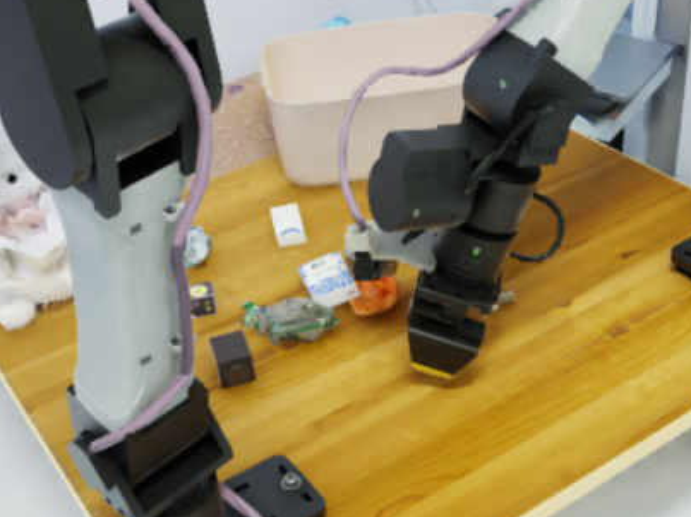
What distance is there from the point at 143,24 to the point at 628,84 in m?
1.048

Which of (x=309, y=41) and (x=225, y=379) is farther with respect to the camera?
(x=309, y=41)

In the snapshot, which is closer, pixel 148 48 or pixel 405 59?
pixel 148 48

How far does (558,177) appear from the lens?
3.790ft

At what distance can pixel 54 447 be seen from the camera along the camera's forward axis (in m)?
0.869

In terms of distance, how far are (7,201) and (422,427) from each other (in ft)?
1.375

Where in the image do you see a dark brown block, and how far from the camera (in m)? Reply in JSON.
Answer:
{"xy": [228, 367], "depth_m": 0.899}

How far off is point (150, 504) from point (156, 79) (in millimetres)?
306

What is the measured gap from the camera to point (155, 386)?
63.4 cm

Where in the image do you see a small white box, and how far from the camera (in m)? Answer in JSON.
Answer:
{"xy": [285, 223], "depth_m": 1.096}

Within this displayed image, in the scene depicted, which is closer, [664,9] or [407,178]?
[407,178]

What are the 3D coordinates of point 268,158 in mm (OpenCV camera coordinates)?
(-91, -119, 1244)

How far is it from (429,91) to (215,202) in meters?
0.267

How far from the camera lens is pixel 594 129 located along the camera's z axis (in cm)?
139.7

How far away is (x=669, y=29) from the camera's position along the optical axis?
5.106 ft

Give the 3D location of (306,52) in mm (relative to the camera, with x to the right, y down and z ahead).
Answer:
(-47, -248, 1267)

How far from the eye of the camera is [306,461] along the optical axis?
0.833 meters

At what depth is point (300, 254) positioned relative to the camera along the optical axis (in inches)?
42.25

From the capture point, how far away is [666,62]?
1.483m
